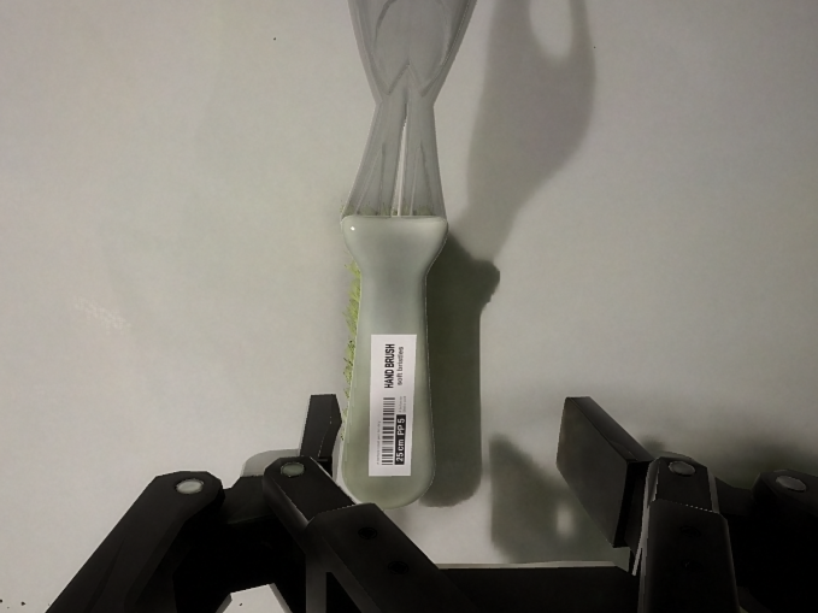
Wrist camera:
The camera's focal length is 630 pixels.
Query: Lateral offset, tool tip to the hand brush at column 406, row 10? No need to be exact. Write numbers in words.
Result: left by one centimetre
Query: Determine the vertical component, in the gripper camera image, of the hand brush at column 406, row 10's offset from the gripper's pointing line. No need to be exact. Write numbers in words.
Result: up by ten centimetres
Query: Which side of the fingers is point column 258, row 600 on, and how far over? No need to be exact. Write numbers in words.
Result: left by eight centimetres
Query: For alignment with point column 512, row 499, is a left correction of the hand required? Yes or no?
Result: no
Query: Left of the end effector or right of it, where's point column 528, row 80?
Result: right
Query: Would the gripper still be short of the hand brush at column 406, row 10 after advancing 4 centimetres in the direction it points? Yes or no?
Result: no
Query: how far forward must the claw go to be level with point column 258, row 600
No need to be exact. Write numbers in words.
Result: eleven centimetres
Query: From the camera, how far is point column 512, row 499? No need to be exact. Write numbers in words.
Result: thirty-one centimetres
